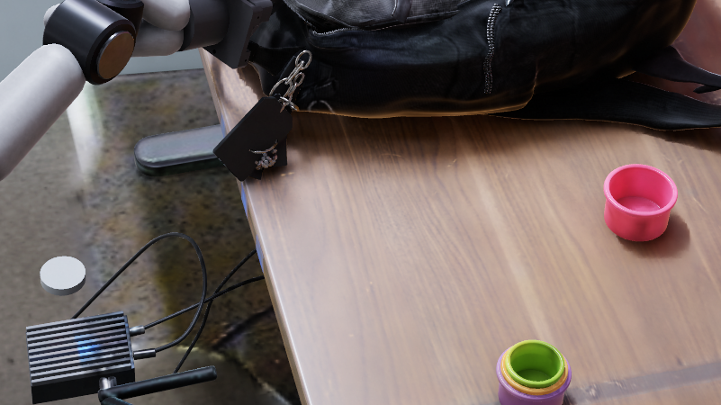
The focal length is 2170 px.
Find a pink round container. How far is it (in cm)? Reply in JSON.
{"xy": [628, 213], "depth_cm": 196.6}
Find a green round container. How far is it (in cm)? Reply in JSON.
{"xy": [548, 364], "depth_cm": 184.3}
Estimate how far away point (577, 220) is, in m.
2.010
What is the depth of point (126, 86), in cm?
342.3
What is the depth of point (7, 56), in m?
3.379
